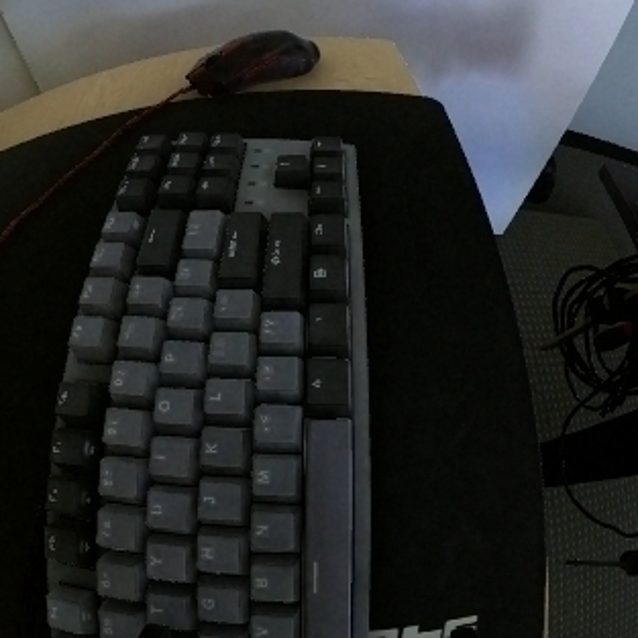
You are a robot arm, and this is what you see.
Input: tcp to the dark cable seen at column 35, row 535 along the approach axis, how far
Measure in cm. Tell me briefly.
Output: Looks like 3.4 cm.
Input: my fingertips and the spot at pixel column 184, row 323, less than 20 cm apart? Write 1 for yes and 0 for no.
Output: 1
Input: In gripper-forward terms, how far away is the spot at pixel column 371, row 610 from the tips (cm)? Tell me briefly.
Output: 3.3 cm.
Input: Sideways distance, fingertips to the dark cable seen at column 35, row 535 (cm)? Tell me briefly.
Output: Looks like 13.7 cm to the left.
Input: Need to know: does aligning with the spot at pixel column 471, row 563 require a leftward move of the jaws? Write 1 for yes and 0 for no.
Output: 0
Input: Need the vertical delta between the gripper's pointing axis and the dark cable seen at column 35, row 535 in end-effector coordinates. Measure in cm. Tell me briefly.
Output: You need 0.5 cm up.
Input: what is distance of the spot at pixel column 471, row 563 to the camera
Measure in cm. Tell me briefly.
Output: Its depth is about 14.6 cm.
